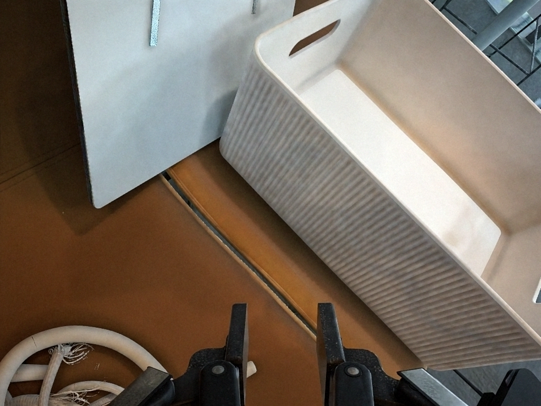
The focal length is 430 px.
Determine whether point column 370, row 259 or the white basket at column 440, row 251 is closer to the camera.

The white basket at column 440, row 251

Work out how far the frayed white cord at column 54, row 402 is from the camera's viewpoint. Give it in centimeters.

34.1 centimeters

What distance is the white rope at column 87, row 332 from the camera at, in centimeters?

36.6 centimeters

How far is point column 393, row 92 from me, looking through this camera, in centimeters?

62.7 centimeters

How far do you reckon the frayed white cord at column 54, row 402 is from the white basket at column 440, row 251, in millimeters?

335 millimeters

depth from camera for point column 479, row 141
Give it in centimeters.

59.0 centimeters

